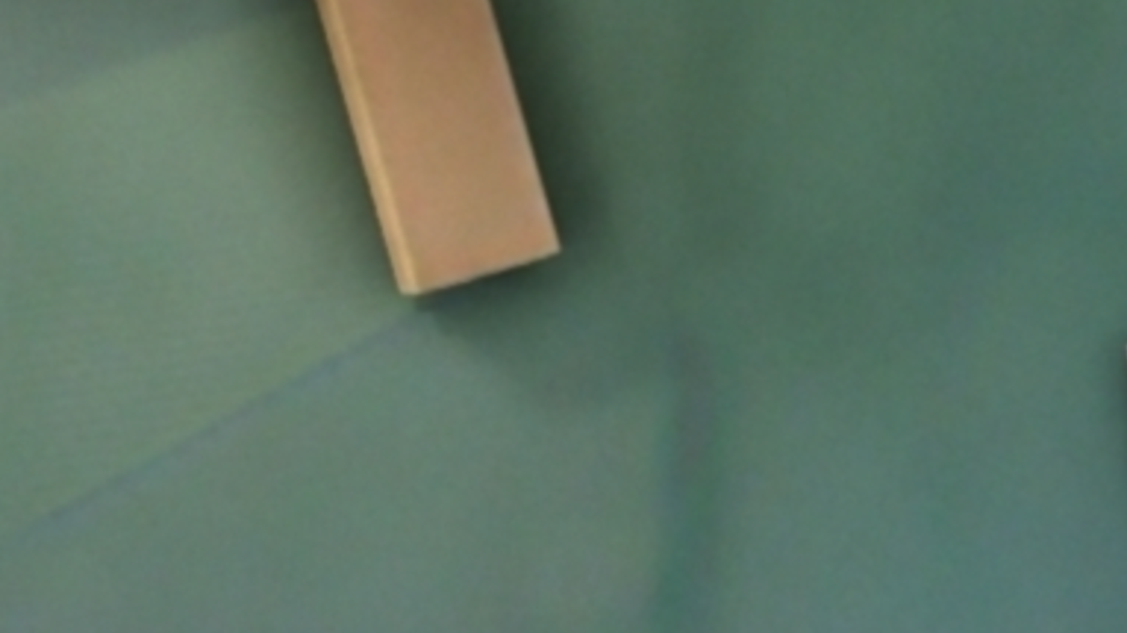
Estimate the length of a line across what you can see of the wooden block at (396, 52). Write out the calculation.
Real span ~ 2.7 cm
Edges: (335, 70), (496, 24)
Span in pixels = sqrt((496 - 335)**2 + (70 - 24)**2) = 167 px
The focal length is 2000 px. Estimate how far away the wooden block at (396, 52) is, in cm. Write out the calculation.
Distance from the camera = focal length * real span / span in pixels = 2000 * 2.7 / 167 = 32.3 cm
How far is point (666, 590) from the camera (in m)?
0.34
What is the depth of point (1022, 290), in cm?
35.9
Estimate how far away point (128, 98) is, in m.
0.32
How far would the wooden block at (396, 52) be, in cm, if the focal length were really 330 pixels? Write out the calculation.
Distance from the camera = focal length * real span / span in pixels = 330 * 2.7 / 167 = 5.3 cm
